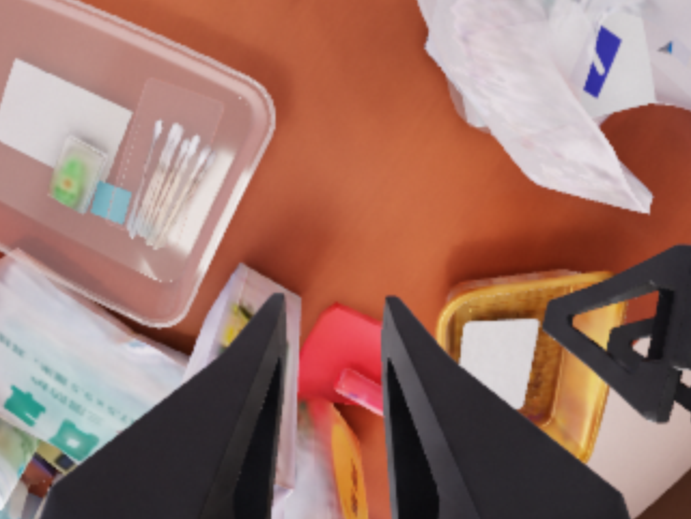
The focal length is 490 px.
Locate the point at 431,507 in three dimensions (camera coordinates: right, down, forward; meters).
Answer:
(0.018, 0.051, 0.093)

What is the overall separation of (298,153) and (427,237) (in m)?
0.101

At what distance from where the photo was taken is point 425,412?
7.3 cm

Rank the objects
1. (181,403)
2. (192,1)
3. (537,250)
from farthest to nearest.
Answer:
(537,250), (192,1), (181,403)

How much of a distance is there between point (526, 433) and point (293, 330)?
9.30 inches

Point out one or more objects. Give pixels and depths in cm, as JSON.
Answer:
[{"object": "cotton swab pack", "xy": [177, 132], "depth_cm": 27.7}, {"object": "crumpled plastic bag", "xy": [509, 33], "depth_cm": 19.5}, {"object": "white card", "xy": [57, 106], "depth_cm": 27.0}]

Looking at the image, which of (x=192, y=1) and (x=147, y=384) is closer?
(x=192, y=1)

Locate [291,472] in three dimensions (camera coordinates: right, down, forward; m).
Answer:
(-0.021, 0.086, 0.186)

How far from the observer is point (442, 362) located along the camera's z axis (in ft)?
0.268

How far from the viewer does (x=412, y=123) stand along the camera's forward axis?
0.296 meters

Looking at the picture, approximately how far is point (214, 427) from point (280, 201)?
0.842ft

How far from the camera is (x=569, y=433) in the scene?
37.3 centimetres

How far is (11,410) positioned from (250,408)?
354 mm

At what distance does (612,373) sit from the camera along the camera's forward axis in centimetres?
17.3

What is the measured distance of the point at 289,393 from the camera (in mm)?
233

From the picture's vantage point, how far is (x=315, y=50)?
276 millimetres

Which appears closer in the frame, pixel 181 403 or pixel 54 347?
pixel 181 403

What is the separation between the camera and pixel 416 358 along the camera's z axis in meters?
0.083
